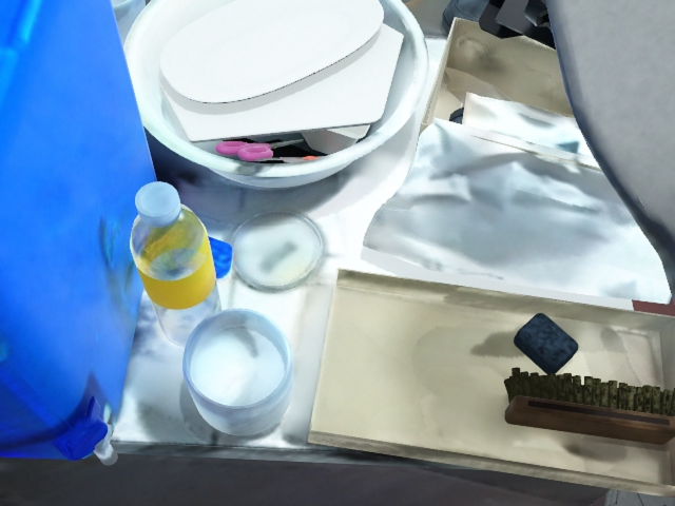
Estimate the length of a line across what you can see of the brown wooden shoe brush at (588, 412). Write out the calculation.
True size ≈ 5.0 cm
Edge pixels: (585, 434), (593, 378)
Size in the image = √((593 - 585)² + (434 - 378)²) = 57 px
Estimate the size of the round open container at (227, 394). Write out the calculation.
True size ≈ 11.0 cm
Edge pixels: (238, 307), (238, 435)
Size in the image = 435 - 307 = 128 px
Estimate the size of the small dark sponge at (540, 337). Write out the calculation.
True size ≈ 5.0 cm
Edge pixels: (525, 324), (566, 362)
Size in the image = √((566 - 525)² + (362 - 324)²) = 56 px
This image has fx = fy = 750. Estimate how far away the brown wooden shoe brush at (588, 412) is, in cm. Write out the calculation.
Depth = focal length · true size / size in the image = 750 · 5.0 / 57 = 65.8 cm
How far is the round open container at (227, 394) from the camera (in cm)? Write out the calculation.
Depth = focal length · true size / size in the image = 750 · 11.0 / 128 = 64.5 cm
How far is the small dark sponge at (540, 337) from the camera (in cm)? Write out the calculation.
Depth = focal length · true size / size in the image = 750 · 5.0 / 56 = 67.0 cm
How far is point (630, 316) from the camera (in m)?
0.708
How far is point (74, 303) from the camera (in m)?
0.523
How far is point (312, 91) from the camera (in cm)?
75.7
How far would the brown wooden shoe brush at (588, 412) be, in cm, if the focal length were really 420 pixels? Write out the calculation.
Depth = focal length · true size / size in the image = 420 · 5.0 / 57 = 36.8 cm
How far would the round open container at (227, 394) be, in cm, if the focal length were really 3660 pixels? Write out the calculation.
Depth = focal length · true size / size in the image = 3660 · 11.0 / 128 = 314.5 cm
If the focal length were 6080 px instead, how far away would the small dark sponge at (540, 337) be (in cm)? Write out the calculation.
Depth = focal length · true size / size in the image = 6080 · 5.0 / 56 = 542.9 cm
